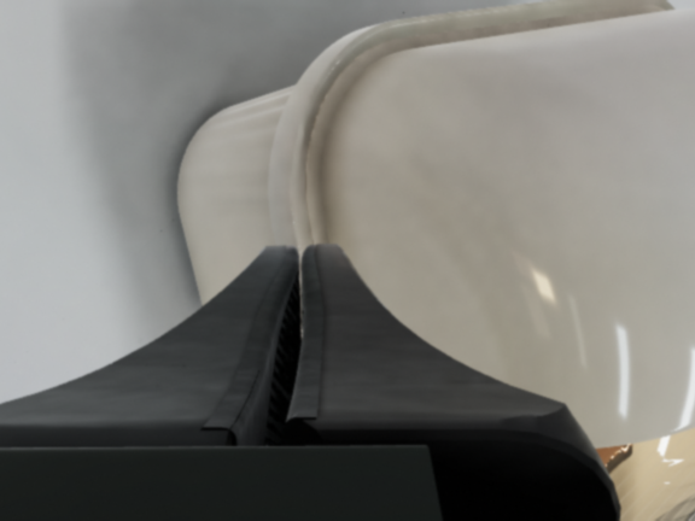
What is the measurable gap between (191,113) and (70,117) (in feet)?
0.212

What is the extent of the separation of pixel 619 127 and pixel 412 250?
7.4 centimetres

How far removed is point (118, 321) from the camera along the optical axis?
0.335 m

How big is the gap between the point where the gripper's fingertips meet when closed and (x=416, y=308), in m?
0.110

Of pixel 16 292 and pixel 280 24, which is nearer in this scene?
pixel 16 292

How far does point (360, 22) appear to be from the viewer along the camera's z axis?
424 mm

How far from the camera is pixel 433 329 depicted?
218 millimetres

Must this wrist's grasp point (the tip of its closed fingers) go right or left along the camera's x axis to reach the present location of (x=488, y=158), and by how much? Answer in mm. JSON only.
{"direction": "right", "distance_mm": 51}

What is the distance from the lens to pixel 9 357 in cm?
30.2

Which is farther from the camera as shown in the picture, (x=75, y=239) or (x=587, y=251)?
(x=75, y=239)

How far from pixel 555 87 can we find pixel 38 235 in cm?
24.0

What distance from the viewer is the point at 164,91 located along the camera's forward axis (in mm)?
342

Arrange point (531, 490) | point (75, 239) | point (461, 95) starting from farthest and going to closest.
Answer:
point (75, 239)
point (461, 95)
point (531, 490)

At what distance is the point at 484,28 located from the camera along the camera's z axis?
29.3 centimetres

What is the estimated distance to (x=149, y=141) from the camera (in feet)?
1.109

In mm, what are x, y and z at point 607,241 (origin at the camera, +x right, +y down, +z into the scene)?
(74, -5, 187)

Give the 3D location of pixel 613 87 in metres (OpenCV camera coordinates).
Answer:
(0.088, -0.057, 0.217)

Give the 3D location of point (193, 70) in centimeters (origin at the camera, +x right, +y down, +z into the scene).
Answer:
(-8.4, -10.4, 35.1)

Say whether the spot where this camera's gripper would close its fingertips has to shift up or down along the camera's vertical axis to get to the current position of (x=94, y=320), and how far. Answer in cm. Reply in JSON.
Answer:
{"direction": "down", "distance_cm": 2.5}

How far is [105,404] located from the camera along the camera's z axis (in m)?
0.053

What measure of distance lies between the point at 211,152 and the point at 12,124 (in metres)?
0.091

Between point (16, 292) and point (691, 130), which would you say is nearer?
point (691, 130)

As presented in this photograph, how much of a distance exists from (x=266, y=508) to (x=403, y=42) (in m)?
0.261

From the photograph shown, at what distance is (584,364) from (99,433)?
169 millimetres

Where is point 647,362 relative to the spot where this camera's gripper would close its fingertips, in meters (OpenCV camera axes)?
(0.093, 0.024, 0.069)

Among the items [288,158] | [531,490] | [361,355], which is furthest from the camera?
[288,158]

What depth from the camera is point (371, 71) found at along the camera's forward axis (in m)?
0.244
